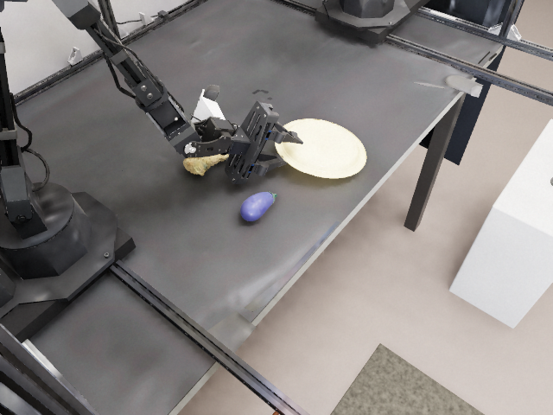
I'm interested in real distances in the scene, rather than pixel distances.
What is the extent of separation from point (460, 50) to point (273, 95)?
479mm

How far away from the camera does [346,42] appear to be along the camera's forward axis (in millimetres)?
1164

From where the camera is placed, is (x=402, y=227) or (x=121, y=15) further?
(x=402, y=227)

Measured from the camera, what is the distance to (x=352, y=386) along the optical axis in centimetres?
135.1

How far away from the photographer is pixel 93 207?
0.774m

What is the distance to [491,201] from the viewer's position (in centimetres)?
179.2

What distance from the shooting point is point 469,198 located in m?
1.805

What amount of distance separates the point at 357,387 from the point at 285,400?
0.826m

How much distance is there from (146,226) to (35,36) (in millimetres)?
555

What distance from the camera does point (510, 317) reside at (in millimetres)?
1438

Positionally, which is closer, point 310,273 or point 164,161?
point 164,161

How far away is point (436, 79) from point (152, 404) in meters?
0.876

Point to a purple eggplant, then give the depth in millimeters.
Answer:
(252,206), 782 millimeters

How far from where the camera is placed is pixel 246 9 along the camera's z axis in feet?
4.185

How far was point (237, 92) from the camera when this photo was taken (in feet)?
3.421

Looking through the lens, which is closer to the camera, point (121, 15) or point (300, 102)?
point (300, 102)

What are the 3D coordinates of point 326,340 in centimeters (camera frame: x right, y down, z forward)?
(15.3, 40.8, 144.8)

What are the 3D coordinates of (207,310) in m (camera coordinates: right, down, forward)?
(-0.102, 0.154, 0.702)

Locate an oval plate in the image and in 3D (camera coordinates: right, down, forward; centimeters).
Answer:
(327, 147), at (9.4, -11.2, 87.6)
